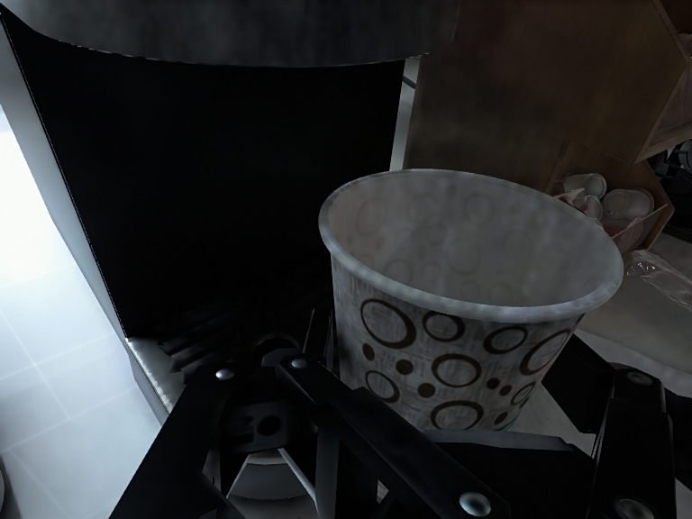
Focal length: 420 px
the small white cup at (633, 200) depth (from camera) (centimetres)	36.1
pixel (406, 478) depth (from camera) (centimetres)	7.0
the clear plastic bag at (632, 266) depth (from camera) (centimetres)	34.3
pixel (96, 356) depth (from camera) (centimetres)	26.5
pixel (244, 285) depth (from camera) (centimetres)	26.8
the white patterned paper cup at (421, 263) depth (from camera) (centimetres)	18.1
more distant: pixel (115, 266) or pixel (362, 295)	pixel (115, 266)
